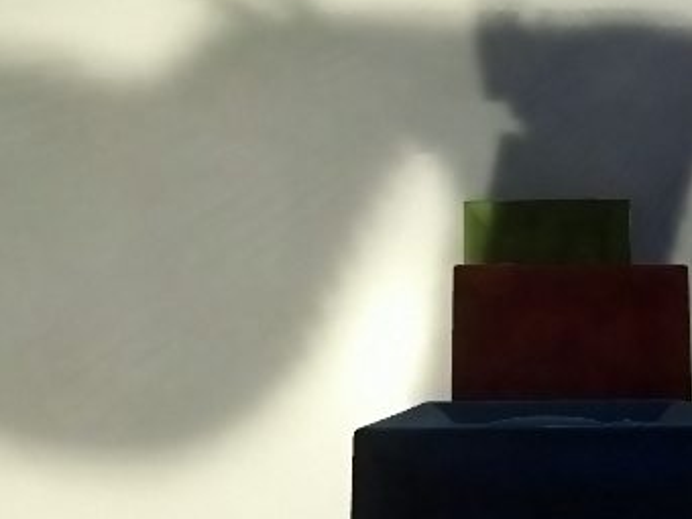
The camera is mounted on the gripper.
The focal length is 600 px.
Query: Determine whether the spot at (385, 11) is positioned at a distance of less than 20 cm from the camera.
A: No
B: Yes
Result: A
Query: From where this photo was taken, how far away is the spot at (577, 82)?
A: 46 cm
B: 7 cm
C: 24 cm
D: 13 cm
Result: C
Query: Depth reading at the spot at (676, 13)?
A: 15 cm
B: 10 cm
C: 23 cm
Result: C
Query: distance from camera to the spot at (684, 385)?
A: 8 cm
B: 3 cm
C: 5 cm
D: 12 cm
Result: D
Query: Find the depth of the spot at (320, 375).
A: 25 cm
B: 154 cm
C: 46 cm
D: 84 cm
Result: A
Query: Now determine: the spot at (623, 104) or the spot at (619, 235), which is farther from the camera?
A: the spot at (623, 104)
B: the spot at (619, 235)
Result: A
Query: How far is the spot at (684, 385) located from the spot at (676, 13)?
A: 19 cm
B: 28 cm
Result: A
